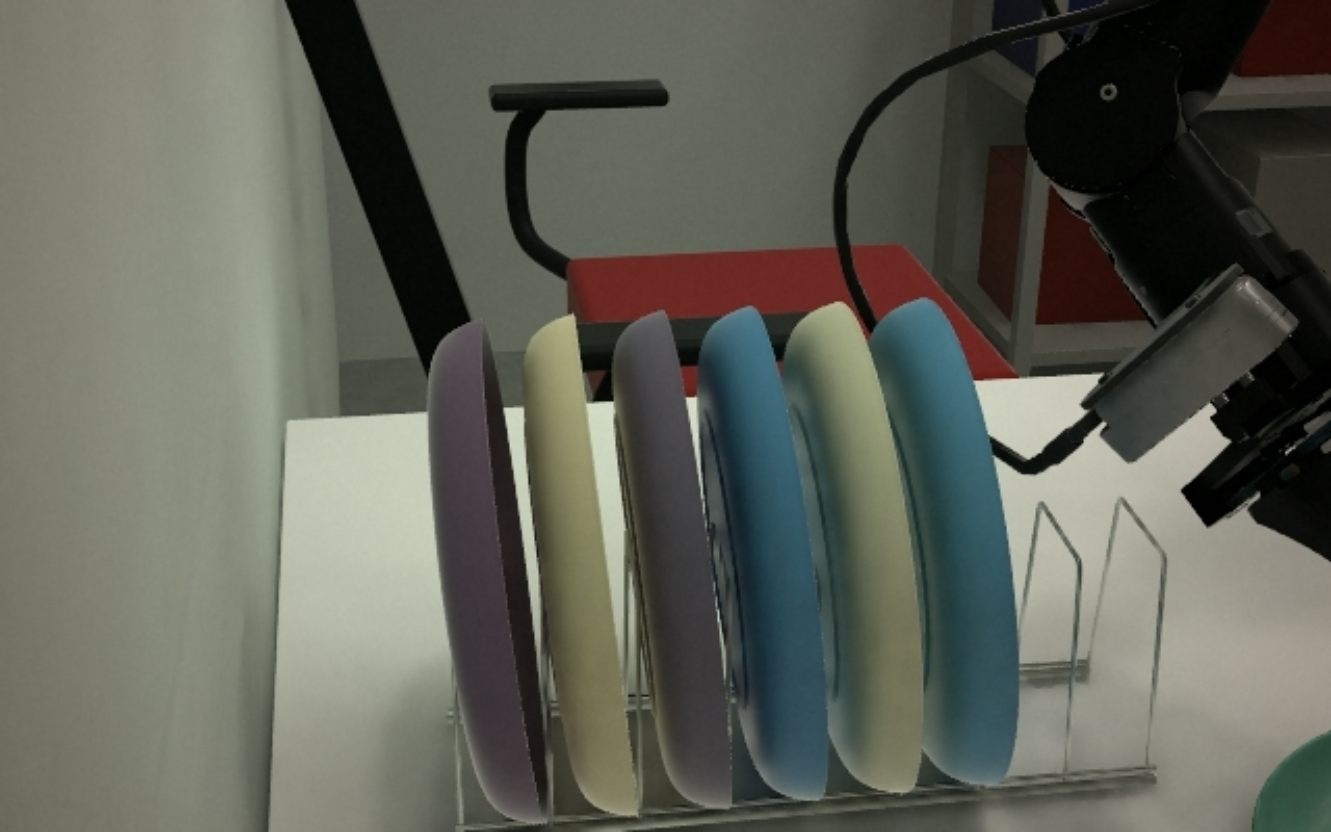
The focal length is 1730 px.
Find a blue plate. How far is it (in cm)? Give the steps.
Position in the image: (733, 487)
Endpoints: (725, 316), (799, 798)
Size in pixels = sqrt((799 - 725)**2 + (798 - 316)**2) = 488 px
True size ~ 18.4 cm
Depth = focal length * true size / size in pixels = 1730 * 18.4 / 488 = 65.2 cm
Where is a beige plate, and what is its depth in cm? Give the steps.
Position in the image: (602, 783)
Endpoints: (542, 328), (604, 811)
Size in pixels = sqrt((604 - 542)**2 + (811 - 328)**2) = 487 px
True size ~ 17.9 cm
Depth = focal length * true size / size in pixels = 1730 * 17.9 / 487 = 63.6 cm
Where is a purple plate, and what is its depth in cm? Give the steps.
Position in the image: (672, 612)
Endpoints: (638, 320), (702, 804)
Size in pixels = sqrt((702 - 638)**2 + (804 - 320)**2) = 488 px
True size ~ 18.2 cm
Depth = focal length * true size / size in pixels = 1730 * 18.2 / 488 = 64.5 cm
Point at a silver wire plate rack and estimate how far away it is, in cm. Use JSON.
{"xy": [880, 801], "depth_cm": 69.9}
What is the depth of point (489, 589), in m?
0.581
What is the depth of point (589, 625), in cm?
58.8
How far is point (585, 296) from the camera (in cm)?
215.3
